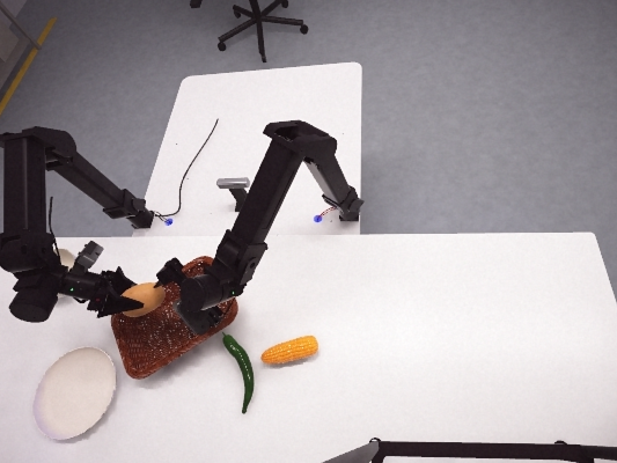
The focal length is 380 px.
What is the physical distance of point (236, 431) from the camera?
0.854 meters

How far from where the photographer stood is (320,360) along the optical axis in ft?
2.916

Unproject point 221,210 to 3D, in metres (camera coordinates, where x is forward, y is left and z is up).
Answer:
(1.168, 0.259, 0.065)

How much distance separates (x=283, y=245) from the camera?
1.049m

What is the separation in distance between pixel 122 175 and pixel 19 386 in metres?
1.576

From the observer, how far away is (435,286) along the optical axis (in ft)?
3.007

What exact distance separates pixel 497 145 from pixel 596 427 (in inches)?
61.21

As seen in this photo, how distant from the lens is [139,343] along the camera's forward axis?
97.1cm

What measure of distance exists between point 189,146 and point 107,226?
1153mm

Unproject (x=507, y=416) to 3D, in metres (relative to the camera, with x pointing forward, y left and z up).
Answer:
(0.764, -0.409, -0.378)

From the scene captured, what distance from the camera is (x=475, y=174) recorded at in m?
1.906

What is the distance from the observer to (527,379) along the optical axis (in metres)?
0.788

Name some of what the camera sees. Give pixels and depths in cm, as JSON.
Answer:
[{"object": "beige plate", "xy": [86, 392], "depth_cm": 95.7}, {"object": "yellow orange corn", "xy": [281, 354], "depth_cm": 86.9}, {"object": "green vegetable", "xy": [240, 354], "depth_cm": 90.3}]

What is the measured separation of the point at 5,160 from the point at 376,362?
0.861 m

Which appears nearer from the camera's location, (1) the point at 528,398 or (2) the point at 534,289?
(1) the point at 528,398

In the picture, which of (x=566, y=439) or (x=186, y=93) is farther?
(x=186, y=93)

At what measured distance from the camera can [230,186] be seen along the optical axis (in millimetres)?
1053

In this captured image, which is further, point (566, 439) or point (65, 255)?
point (65, 255)
